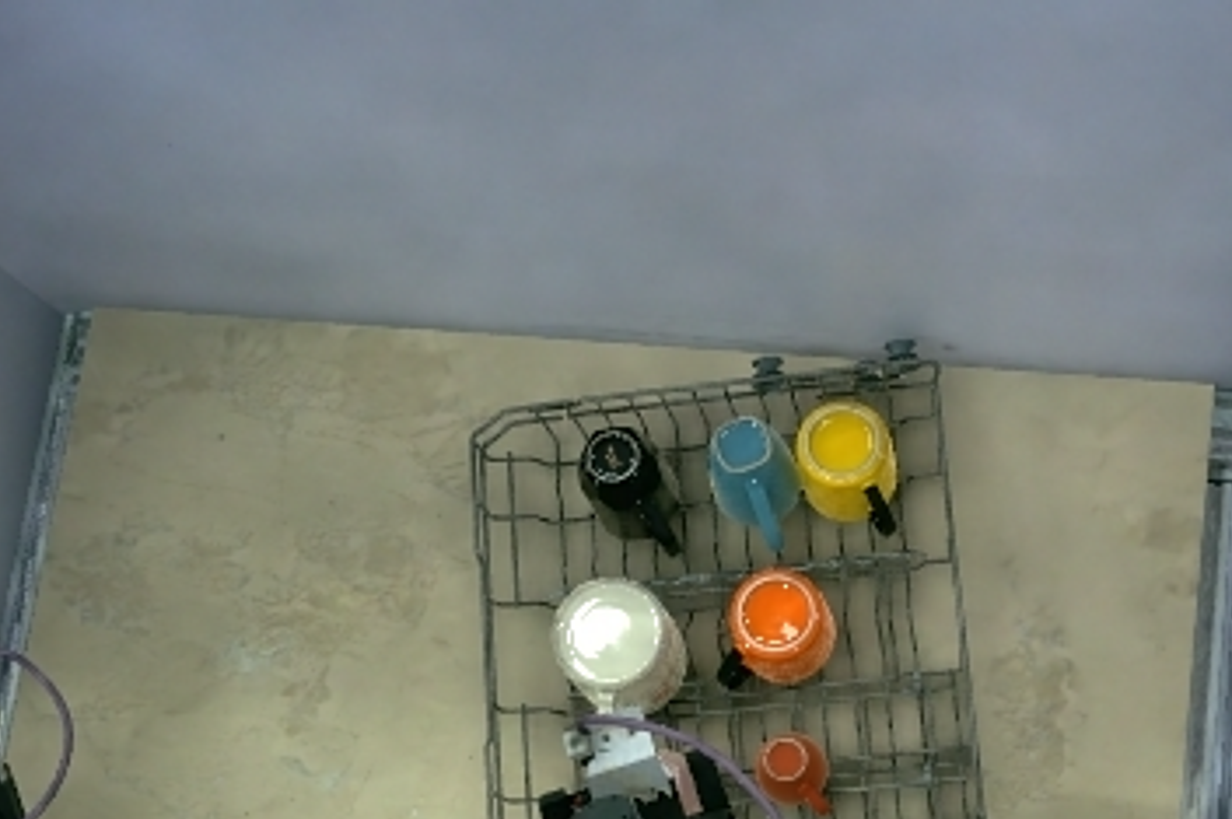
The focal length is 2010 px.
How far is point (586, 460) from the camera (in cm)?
178.8
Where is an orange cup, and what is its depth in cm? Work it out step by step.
Position in the image: (778, 624)
Edges: (731, 625), (832, 649)
Size in the image = √((832 − 731)² + (649 − 625)²) = 104 px
Physical size ≈ 9.7 cm
Distance = focal length × physical size ÷ size in the image = 2010 × 9.7 ÷ 104 = 187.5 cm
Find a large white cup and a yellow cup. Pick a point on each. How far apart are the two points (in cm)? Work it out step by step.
Large white cup: at (642, 666), depth ≈ 174.3 cm
Yellow cup: at (848, 470), depth ≈ 178.8 cm
Gap across the image ≈ 25.1 cm
Depth gap = 178.8 − 174.3 = 4.5 cm
Total distance = √(gap across the image² + depth gap²) = √(25.1² + 4.5²) = 25.5 cm
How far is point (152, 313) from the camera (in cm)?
200.2
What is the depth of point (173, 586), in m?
1.94
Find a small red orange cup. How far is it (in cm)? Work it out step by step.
Position in the image: (785, 757)
Edges: (756, 773), (828, 773)
Size in the image = 828 − 756 = 72 px
Physical size ≈ 6.6 cm
Distance = focal length × physical size ÷ size in the image = 2010 × 6.6 ÷ 72 = 184.2 cm
